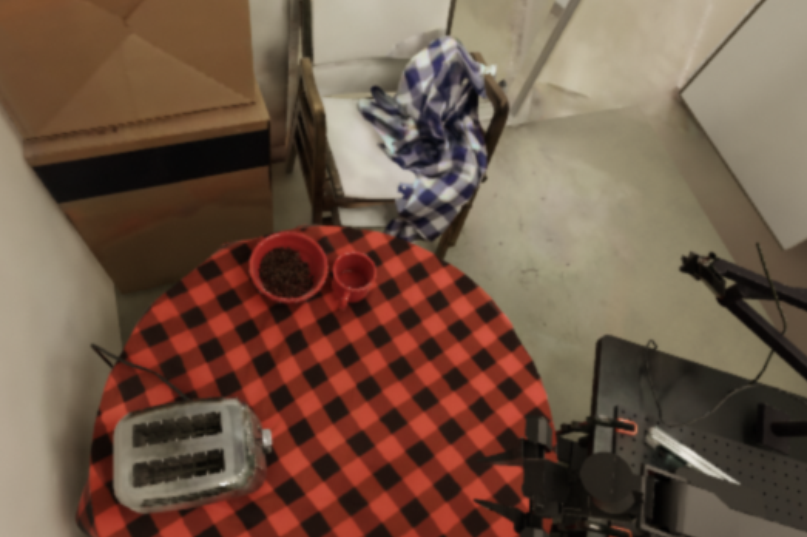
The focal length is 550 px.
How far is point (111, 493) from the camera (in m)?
0.974
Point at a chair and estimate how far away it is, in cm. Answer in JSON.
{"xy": [352, 17], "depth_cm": 156.0}
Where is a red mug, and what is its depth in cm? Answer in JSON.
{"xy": [358, 278], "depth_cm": 122.4}
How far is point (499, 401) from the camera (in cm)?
115.2
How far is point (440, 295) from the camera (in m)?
1.239
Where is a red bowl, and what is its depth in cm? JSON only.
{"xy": [306, 244], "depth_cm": 118.9}
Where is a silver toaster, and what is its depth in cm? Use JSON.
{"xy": [153, 463], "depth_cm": 88.0}
